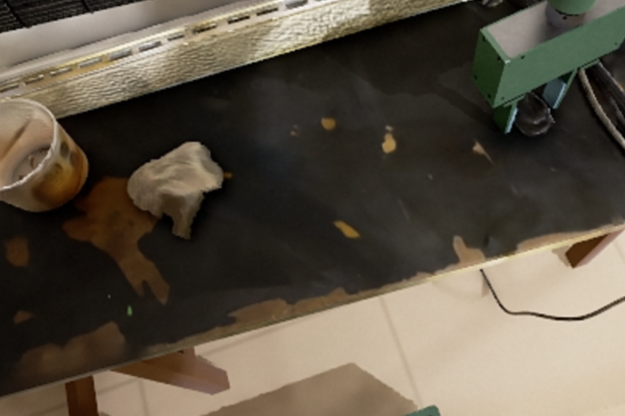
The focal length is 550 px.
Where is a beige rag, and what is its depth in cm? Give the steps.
Position in the image: (160, 184)
Edges: (154, 214), (205, 148)
Apparent size = √((205 − 154)² + (214 − 148)²) = 83 px
Real size ≈ 9.7 cm
Distance = focal length × real size / apparent size = 550 × 9.7 / 83 = 64.3 cm
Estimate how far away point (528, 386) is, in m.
1.255
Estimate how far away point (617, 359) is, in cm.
127.0
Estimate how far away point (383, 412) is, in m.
1.245
